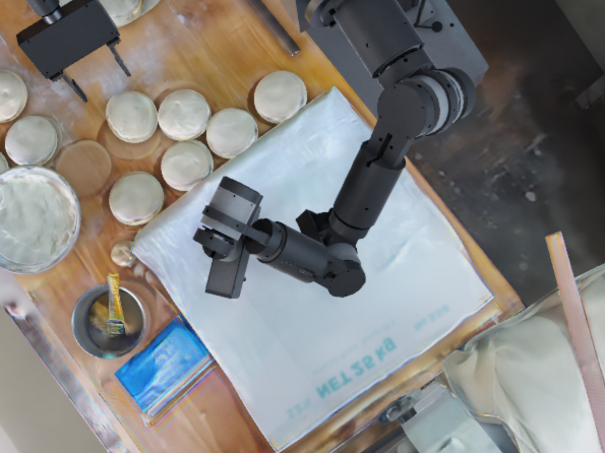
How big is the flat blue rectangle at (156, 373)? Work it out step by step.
Physical span: about 16.8 cm
Opposite edges: (131, 396), (198, 336)
Apparent span = sqrt((198 - 131)^2 + (396 - 336)^2) = 90 px
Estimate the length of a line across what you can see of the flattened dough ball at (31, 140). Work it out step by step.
Physical span: about 10.0 cm
Opposite edges: (5, 140), (56, 140)
Apparent span = 56 - 5 = 51 px
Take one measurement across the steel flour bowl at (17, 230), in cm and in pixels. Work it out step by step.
Physical span: about 20.6 cm
Opposite edges: (27, 164), (27, 274)
Apparent span = 274 - 164 = 110 px
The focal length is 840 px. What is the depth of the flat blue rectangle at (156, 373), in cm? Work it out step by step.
Depth = focal length * physical span / apparent span = 840 * 16.8 / 90 = 156.8 cm
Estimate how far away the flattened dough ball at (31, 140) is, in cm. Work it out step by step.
Depth = focal length * physical span / apparent span = 840 * 10.0 / 51 = 164.7 cm
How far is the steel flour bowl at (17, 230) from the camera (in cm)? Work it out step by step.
Depth = focal length * physical span / apparent span = 840 * 20.6 / 110 = 157.3 cm
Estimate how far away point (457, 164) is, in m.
2.380
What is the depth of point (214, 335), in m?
1.561
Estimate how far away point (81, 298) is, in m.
1.528
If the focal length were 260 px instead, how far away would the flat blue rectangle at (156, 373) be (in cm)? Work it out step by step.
Depth = focal length * physical span / apparent span = 260 * 16.8 / 90 = 48.5 cm
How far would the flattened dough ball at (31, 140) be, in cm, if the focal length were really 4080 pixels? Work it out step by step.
Depth = focal length * physical span / apparent span = 4080 * 10.0 / 51 = 800.0 cm
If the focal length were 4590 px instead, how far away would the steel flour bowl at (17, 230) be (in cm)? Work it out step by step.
Depth = focal length * physical span / apparent span = 4590 * 20.6 / 110 = 859.6 cm
